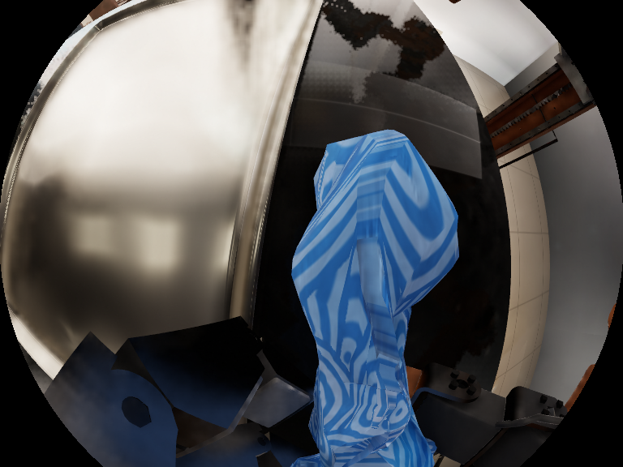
Q: Estimate the distance between the camera and the blue cloth located at (353,310). I need it in inches.
A: approximately 1.4 inches
Q: Estimate the distance between the camera and point (75,235). I need it in inches.
A: approximately 5.0 inches
Q: Estimate the distance between the camera and point (212,143). I need it in inches.
A: approximately 6.2 inches
